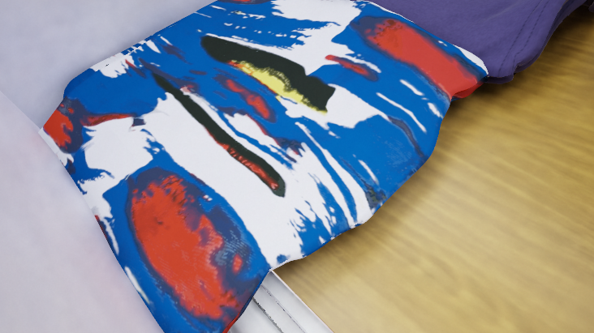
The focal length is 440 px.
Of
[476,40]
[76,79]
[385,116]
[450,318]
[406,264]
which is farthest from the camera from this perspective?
[76,79]

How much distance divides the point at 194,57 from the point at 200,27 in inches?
1.52

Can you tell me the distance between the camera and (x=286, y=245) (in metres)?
0.209

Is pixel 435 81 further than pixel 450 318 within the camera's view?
Yes

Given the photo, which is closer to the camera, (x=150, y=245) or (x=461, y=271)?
(x=461, y=271)

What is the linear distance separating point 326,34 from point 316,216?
0.484 ft

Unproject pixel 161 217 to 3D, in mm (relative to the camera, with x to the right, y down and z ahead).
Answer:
(-75, 28, 244)

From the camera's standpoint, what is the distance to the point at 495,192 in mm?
233

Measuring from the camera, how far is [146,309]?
0.209 metres

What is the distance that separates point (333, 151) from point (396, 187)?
0.039 metres

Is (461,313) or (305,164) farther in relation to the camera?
(305,164)

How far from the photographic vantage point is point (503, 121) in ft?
0.853

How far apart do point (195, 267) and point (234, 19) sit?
0.769 ft

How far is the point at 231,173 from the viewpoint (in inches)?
9.80

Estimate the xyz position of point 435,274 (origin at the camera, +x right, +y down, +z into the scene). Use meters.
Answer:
(0.068, 0.053, 0.215)

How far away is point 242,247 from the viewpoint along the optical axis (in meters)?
0.210

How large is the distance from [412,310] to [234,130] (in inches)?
5.97

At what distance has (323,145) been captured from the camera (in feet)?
0.805

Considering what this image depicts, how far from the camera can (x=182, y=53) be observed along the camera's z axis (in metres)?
0.357

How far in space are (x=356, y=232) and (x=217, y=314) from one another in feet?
0.283

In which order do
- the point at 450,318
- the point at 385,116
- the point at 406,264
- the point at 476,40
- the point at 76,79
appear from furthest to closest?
the point at 76,79 > the point at 476,40 > the point at 385,116 > the point at 406,264 > the point at 450,318

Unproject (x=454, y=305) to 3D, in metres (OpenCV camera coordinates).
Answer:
(0.073, 0.064, 0.203)

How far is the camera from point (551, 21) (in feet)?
0.815
